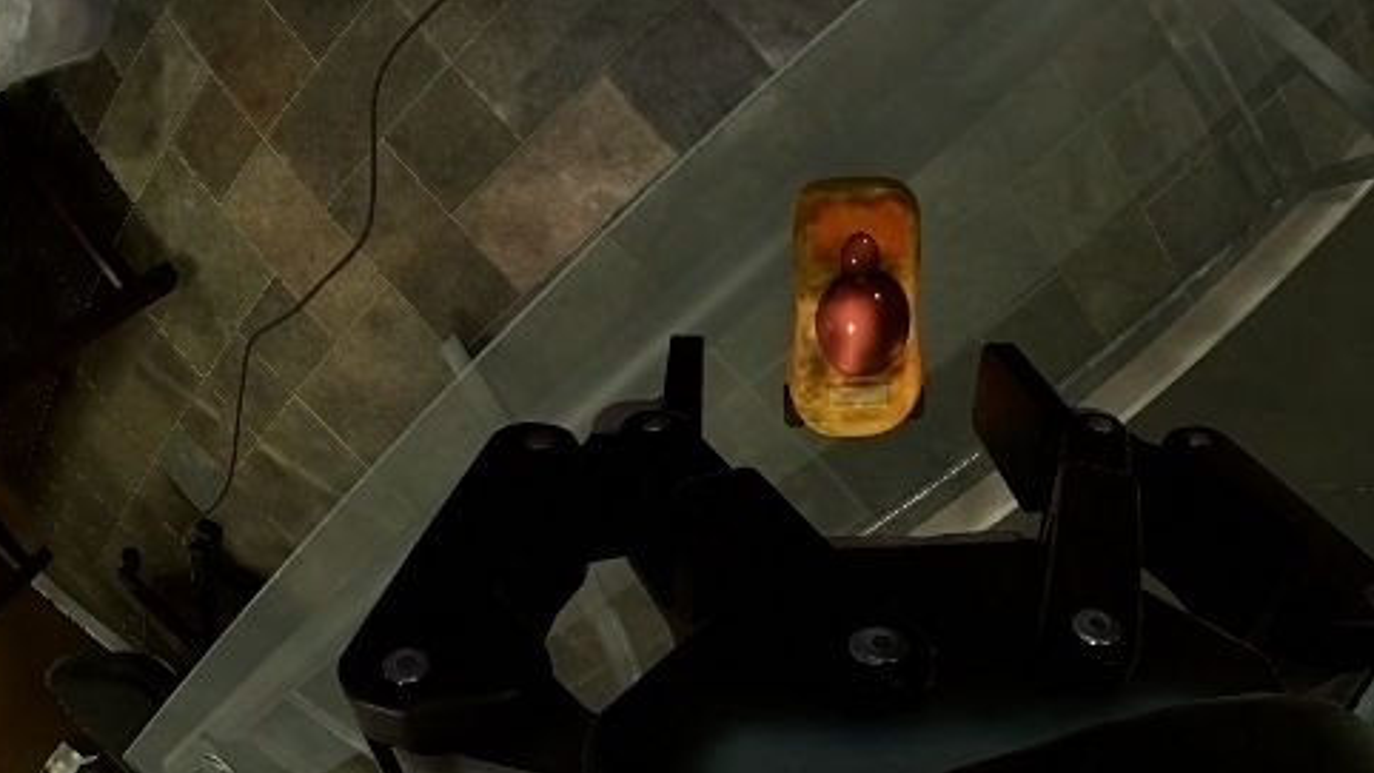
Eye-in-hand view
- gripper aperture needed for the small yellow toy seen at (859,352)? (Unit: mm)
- It measures about 34 millimetres.
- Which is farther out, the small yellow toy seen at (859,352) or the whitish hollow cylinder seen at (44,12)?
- the whitish hollow cylinder
